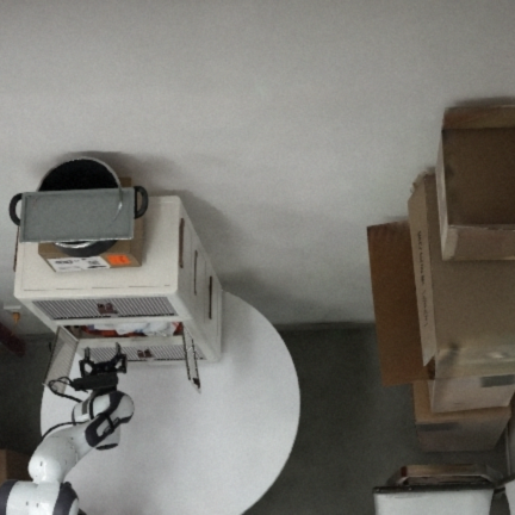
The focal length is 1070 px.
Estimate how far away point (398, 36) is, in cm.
242.3
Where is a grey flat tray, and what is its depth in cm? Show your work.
Pixel: (88, 223)
Edge pixels: (20, 217), (133, 213)
Apparent size = sqrt((133 - 20)^2 + (217 - 213)^2) = 113 px
True size ≈ 30.0 cm
Distance = focal length * true size / apparent size = 1070 * 30.0 / 113 = 284.1 cm
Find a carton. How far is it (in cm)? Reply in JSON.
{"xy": [479, 213], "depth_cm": 272.1}
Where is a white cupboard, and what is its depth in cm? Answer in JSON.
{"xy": [185, 343], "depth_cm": 330.6}
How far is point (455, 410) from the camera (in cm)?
371.9
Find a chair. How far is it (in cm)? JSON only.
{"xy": [417, 502], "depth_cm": 380.3}
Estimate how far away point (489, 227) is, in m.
2.67
